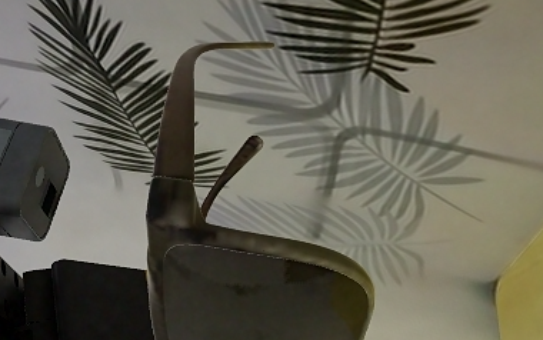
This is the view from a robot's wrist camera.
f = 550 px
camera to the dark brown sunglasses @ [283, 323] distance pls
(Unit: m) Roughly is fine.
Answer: ~0.12 m
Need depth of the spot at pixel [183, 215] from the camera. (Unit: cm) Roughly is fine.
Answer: ~10 cm
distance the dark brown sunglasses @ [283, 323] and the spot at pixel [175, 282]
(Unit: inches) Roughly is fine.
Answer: ~1 in
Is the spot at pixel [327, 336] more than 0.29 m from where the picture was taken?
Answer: No
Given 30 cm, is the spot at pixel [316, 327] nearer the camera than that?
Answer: Yes
